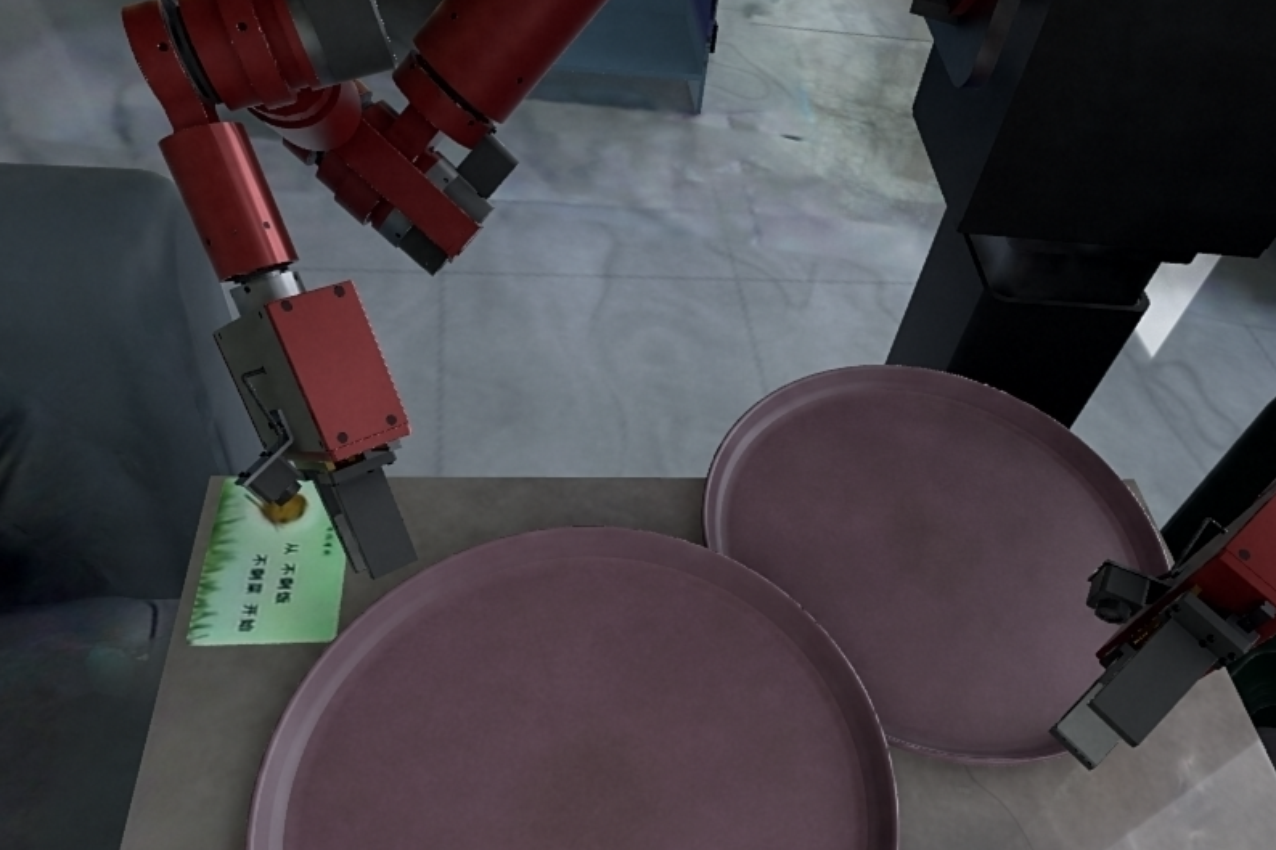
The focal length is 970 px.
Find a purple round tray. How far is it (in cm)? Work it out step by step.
Position in the image: (664, 756)
Endpoints: (244, 834), (899, 834)
Size in pixels = 899 - 244 = 655 px
Actual size ~ 35.3 cm
Depth = focal length * actual size / size in pixels = 970 * 35.3 / 655 = 52.3 cm
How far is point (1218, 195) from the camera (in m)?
0.78
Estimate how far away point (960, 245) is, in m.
0.92
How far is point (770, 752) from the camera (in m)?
0.57
